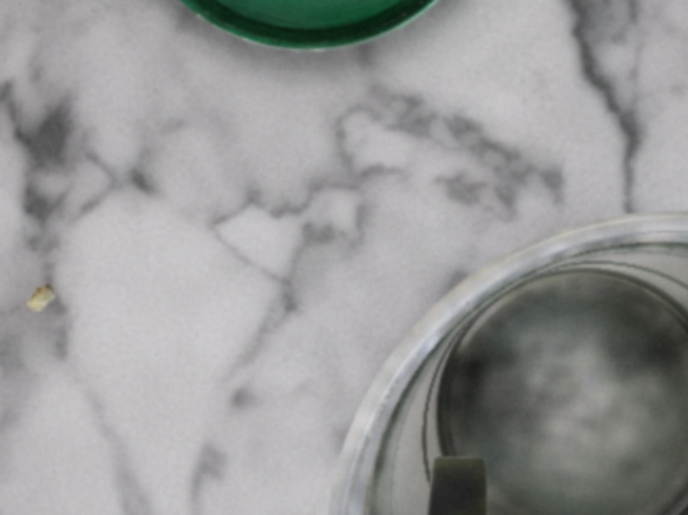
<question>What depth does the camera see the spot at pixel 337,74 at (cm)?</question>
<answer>28.8 cm</answer>
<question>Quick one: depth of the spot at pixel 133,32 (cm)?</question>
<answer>29.2 cm</answer>
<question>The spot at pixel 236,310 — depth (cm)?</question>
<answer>29.3 cm</answer>
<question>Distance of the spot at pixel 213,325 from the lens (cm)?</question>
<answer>29.4 cm</answer>
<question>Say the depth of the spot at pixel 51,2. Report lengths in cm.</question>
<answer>29.3 cm</answer>
